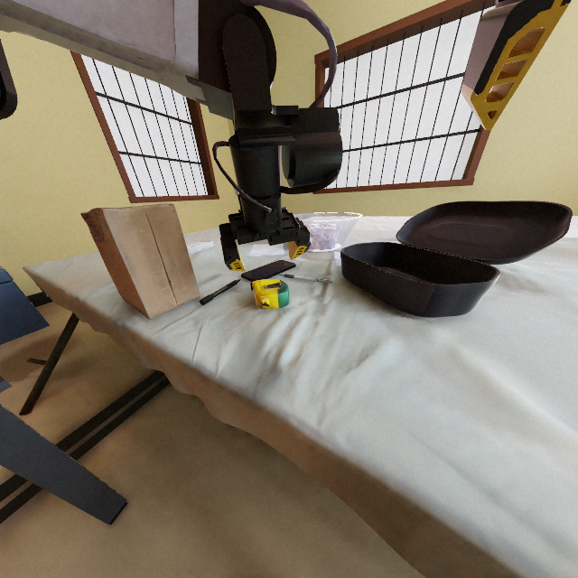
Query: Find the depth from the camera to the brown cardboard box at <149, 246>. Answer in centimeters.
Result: 32.7 centimeters
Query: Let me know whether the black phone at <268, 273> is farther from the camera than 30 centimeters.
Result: yes
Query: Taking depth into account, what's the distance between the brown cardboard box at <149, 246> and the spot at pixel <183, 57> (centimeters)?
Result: 27.1 centimeters
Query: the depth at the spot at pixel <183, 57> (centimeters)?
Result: 14.6 centimeters
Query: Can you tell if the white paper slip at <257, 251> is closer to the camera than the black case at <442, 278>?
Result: no
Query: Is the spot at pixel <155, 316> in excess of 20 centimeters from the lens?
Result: yes
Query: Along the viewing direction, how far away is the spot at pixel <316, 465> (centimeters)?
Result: 20.9 centimeters
